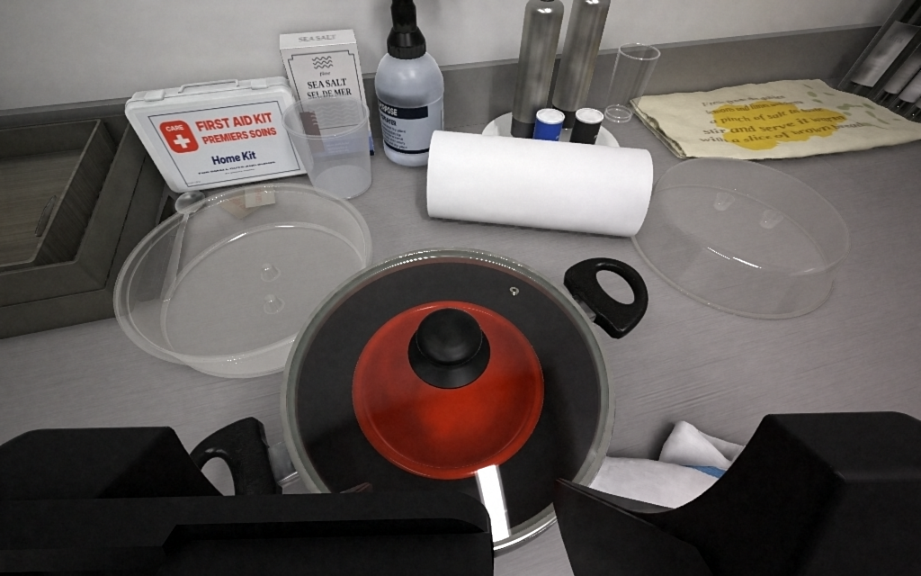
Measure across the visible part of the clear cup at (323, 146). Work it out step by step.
Actual size ~ 9.7 cm
Endpoints: (295, 147), (369, 145)
Size in the image = sqrt((369 - 295)**2 + (147 - 145)**2) = 74 px
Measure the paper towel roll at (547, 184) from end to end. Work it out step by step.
Actual size ~ 27.9 cm
Endpoints: (427, 174), (651, 194)
Size in the image = sqrt((651 - 427)**2 + (194 - 174)**2) = 225 px
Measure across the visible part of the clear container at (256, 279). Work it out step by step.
Actual size ~ 26.0 cm
Endpoints: (166, 360), (310, 185)
Size in the image = sqrt((310 - 166)**2 + (360 - 185)**2) = 227 px
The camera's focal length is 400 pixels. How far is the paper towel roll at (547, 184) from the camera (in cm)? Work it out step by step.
Distance from the camera = focal length * actual size / size in the image = 400 * 27.9 / 225 = 49.6 cm
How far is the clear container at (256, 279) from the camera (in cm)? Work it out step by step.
Distance from the camera = focal length * actual size / size in the image = 400 * 26.0 / 227 = 45.8 cm
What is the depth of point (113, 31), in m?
0.511
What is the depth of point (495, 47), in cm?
65.6
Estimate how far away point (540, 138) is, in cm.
59.1
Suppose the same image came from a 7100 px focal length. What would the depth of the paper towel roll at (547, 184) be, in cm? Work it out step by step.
Distance from the camera = focal length * actual size / size in the image = 7100 * 27.9 / 225 = 880.4 cm
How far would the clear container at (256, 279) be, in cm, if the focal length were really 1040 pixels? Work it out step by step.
Distance from the camera = focal length * actual size / size in the image = 1040 * 26.0 / 227 = 119.1 cm
